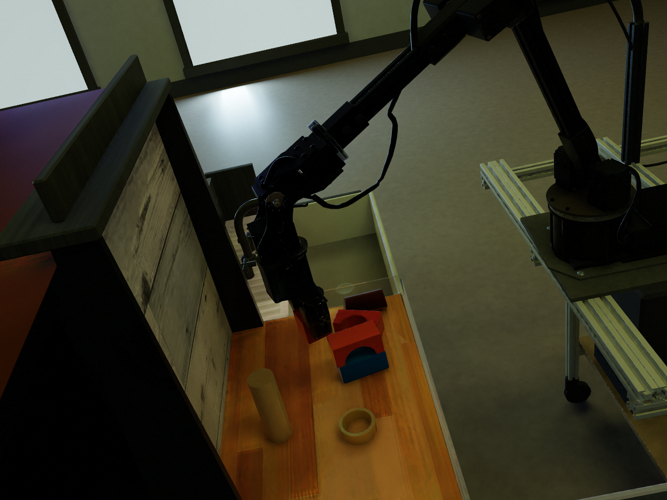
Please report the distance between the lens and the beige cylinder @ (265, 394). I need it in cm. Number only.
66.8
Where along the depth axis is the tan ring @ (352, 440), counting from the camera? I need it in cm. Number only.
68.1
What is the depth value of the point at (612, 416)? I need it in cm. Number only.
130.6
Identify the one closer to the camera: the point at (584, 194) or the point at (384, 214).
point at (584, 194)
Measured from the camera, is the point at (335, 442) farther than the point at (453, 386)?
Nope
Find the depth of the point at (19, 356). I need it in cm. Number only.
64.6
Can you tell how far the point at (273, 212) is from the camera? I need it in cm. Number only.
59.8
